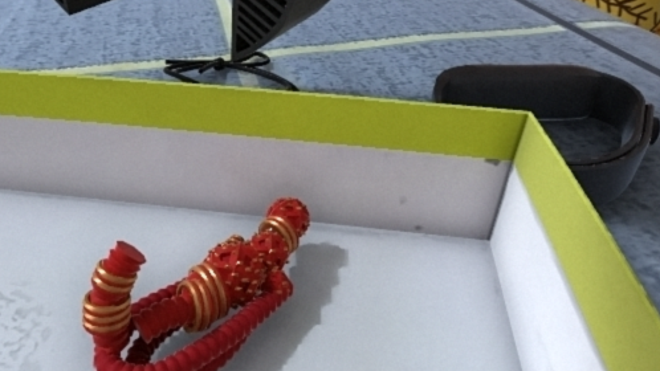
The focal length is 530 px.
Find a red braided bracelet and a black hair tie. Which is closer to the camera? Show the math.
Red braided bracelet: at (108, 305), depth ≈ 8.6 cm
Black hair tie: at (218, 62), depth ≈ 21.0 cm
Depths: 8.6 < 21.0
Answer: red braided bracelet
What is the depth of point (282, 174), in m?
0.130
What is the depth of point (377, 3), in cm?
29.0
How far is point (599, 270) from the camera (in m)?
0.080
